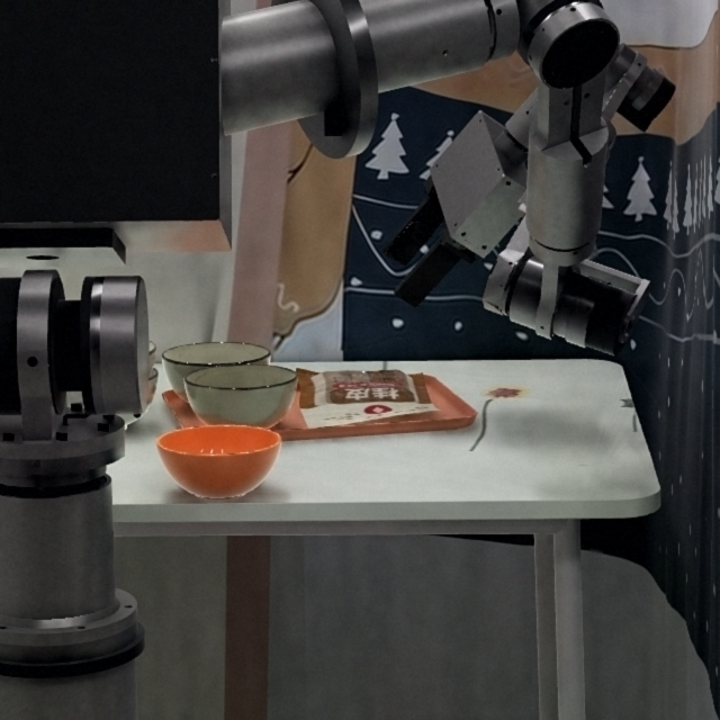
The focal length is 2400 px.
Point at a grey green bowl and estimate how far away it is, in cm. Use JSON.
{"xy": [261, 397], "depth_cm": 236.5}
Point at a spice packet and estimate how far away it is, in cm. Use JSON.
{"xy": [372, 395], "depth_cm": 250.6}
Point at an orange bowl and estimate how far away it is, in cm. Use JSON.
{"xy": [217, 453], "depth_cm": 224.5}
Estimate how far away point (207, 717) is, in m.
2.880
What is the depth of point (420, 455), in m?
2.335
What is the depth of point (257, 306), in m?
2.750
